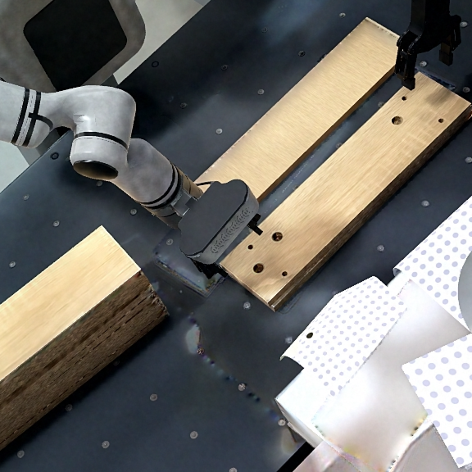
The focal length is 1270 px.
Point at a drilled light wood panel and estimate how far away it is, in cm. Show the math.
Pixel: (367, 151)
Edges: (243, 285), (446, 87)
Size in the image = √((446 − 243)² + (285 − 87)²) = 284 px
True size ≈ 37.7 cm
Depth = focal length × true size ÷ size in the image = 1270 × 37.7 ÷ 284 = 168.6 cm
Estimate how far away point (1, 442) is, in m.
1.589
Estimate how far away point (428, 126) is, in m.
1.634
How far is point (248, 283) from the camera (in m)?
1.590
